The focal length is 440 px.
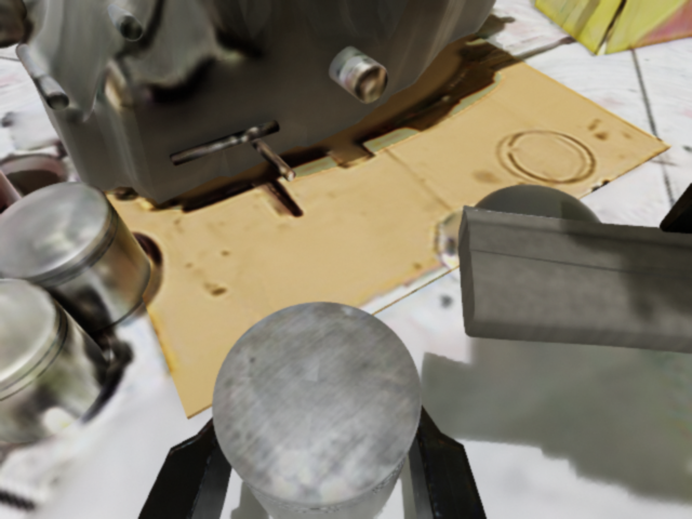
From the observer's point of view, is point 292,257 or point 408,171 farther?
point 408,171

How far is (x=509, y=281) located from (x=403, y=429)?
0.147 feet

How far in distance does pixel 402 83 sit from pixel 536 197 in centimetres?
16.4

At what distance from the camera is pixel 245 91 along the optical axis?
0.769 feet

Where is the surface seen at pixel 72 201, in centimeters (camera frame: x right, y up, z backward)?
(-13.1, 2.8, -21.1)

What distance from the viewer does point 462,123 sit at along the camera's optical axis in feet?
1.110

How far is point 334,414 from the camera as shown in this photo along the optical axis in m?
0.106

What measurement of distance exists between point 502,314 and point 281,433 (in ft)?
0.190

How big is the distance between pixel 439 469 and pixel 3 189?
0.256 metres

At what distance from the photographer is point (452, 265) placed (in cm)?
25.2

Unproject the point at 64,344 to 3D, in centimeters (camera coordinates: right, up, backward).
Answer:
(-11.6, -3.5, -18.1)

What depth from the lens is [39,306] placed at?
0.179 meters

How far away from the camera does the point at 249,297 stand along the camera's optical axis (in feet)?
0.777

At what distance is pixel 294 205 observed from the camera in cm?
28.1

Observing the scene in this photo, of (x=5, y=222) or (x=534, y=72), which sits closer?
(x=5, y=222)

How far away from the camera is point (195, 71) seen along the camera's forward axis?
0.681ft
